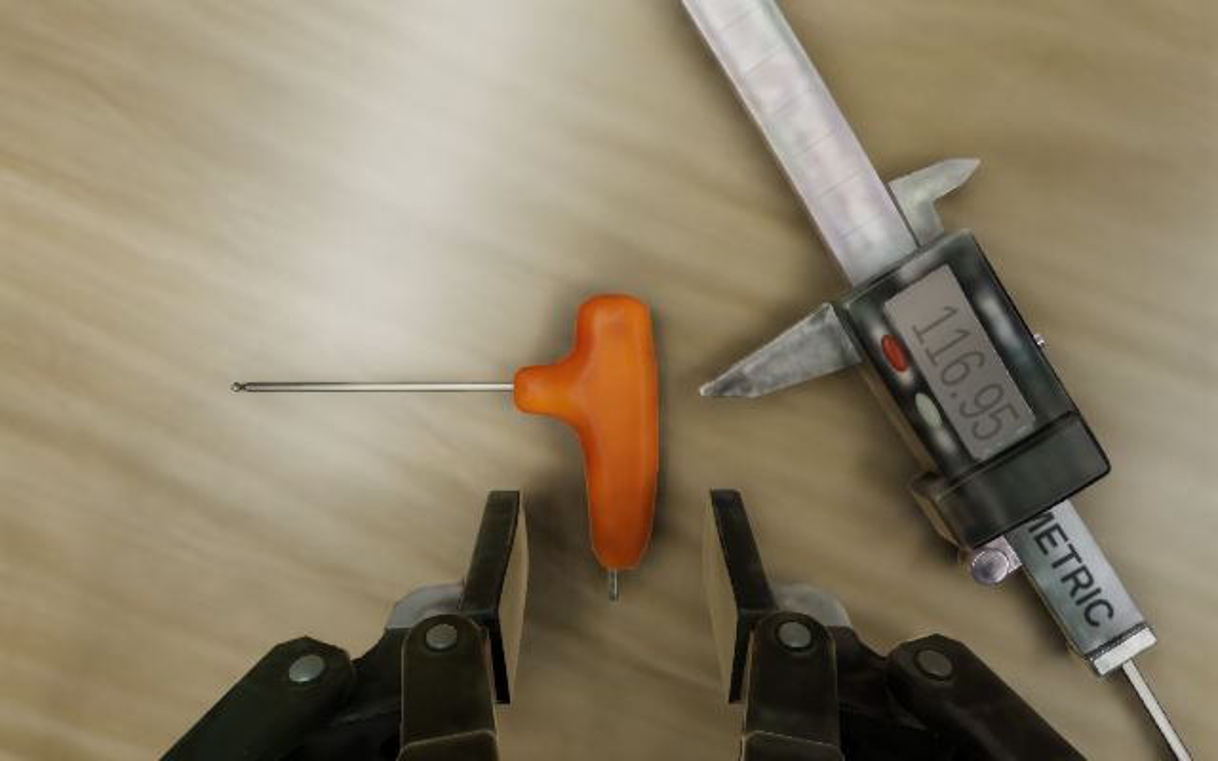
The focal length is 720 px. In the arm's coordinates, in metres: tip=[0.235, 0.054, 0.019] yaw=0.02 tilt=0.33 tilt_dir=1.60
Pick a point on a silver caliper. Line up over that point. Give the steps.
Silver caliper: at (958, 368)
Going straight down, the gripper lands at: (615, 505)
Gap right in the image ≈ 0.071 m
Gap up in the image ≈ 0.034 m
Image right, in the arm's axes = (cos(yaw), sin(yaw)) = (cos(0.02), sin(0.02)) = (1.000, 0.020)
Image up, in the arm's axes = (-sin(yaw), cos(yaw)) = (-0.020, 1.000)
Move = gap right · image right + gap up · image up = 0.071 · (1.000, 0.020) + 0.034 · (-0.020, 1.000) = (0.070, 0.035) m
New position = tip + move = (0.235, 0.054) + (0.070, 0.035) = (0.305, 0.089) m
Length of the move = √(0.070² + 0.035²) = 0.078 m
Lined up to begin with (within 0.02 m)? 0.078 ≥ 0.02, so no
